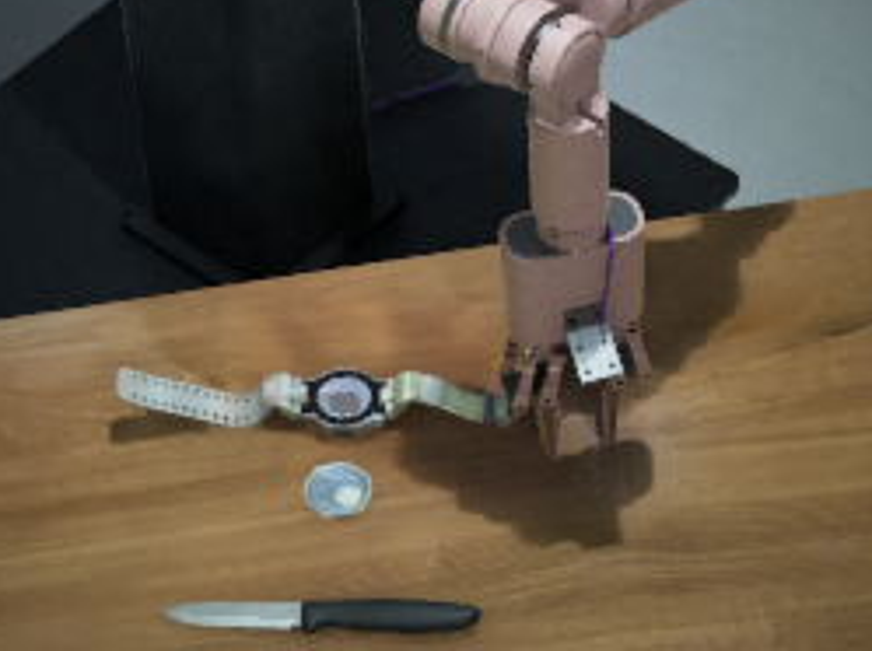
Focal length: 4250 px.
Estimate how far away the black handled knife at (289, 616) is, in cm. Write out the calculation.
Actual size: about 19.5 cm
Opposite edges: (172, 616), (479, 616)
Apparent size = 479 - 172 = 307 px
Depth = focal length * actual size / apparent size = 4250 * 19.5 / 307 = 270.0 cm
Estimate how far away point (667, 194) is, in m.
3.52
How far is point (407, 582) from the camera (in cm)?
270.7
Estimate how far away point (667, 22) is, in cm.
411.5
